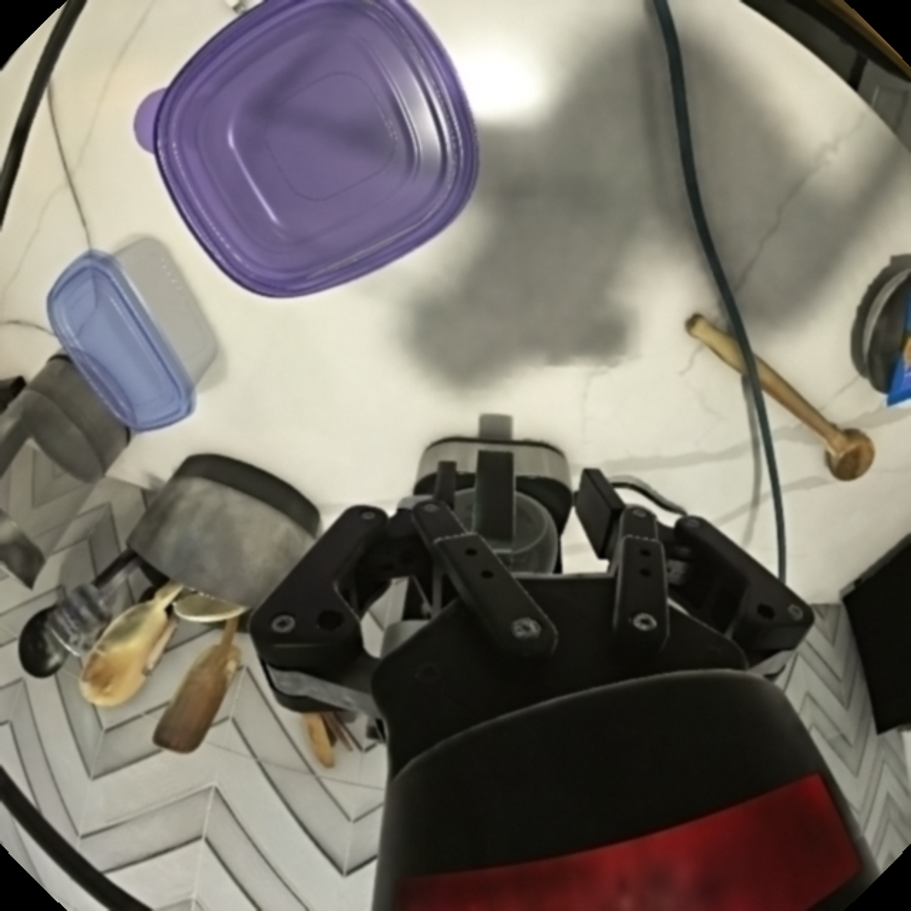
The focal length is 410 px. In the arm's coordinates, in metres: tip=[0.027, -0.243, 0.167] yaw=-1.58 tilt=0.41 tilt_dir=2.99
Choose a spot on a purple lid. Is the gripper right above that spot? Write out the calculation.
Purple lid: pixel (359, 158)
Spot straight below the gripper: (511, 318)
Offset right in the image ≈ -0.088 m
Offset up in the image ≈ 0.114 m
Image right, in the arm's axes = (cos(yaw), sin(yaw)) = (cos(-1.58), sin(-1.58)) = (-0.009, -1.000)
Image up, in the arm's axes = (-sin(yaw), cos(yaw)) = (1.000, -0.009)
Move = offset right × image right + offset up × image up = -0.088 × (-0.009, -1.000) + 0.114 × (1.000, -0.009) = (0.115, 0.087) m
New position = tip + move = (0.027, -0.243) + (0.115, 0.087) = (0.142, -0.156) m
Length of the move = √(0.115² + 0.087²) = 0.144 m
Lined up (within 0.02 m)? 0.144 ≥ 0.02, so no
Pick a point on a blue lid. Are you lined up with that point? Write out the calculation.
Blue lid: pixel (101, 346)
Spot straight below the gripper: (511, 318)
Offset right in the image ≈ -0.317 m
Offset up in the image ≈ 0.013 m, after correcting for the viewing angle (in raw pixels, the point is below the landing spot)
Image right, in the arm's axes = (cos(yaw), sin(yaw)) = (cos(-1.58), sin(-1.58)) = (-0.009, -1.000)
Image up, in the arm's axes = (-sin(yaw), cos(yaw)) = (1.000, -0.009)
Move = offset right × image right + offset up × image up = -0.317 × (-0.009, -1.000) + 0.013 × (1.000, -0.009) = (0.016, 0.317) m
New position = tip + move = (0.027, -0.243) + (0.016, 0.317) = (0.043, 0.074) m
Length of the move = √(0.016² + 0.317²) = 0.317 m
Lined up (within 0.02 m)? 0.317 ≥ 0.02, so no
